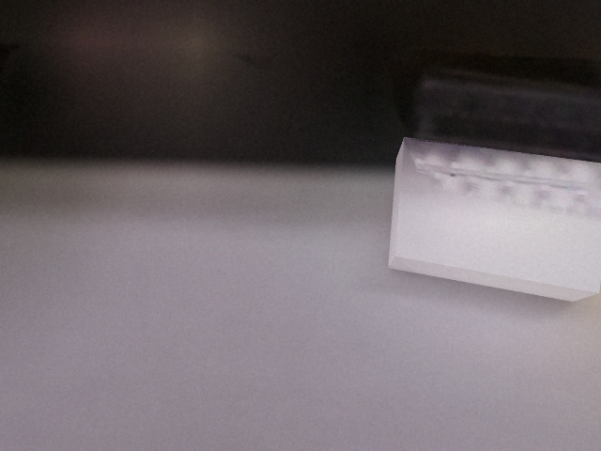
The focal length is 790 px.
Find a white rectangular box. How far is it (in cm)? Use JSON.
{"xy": [485, 194], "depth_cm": 95.0}
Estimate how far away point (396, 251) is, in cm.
93.7
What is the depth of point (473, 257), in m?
0.935
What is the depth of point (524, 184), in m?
0.953
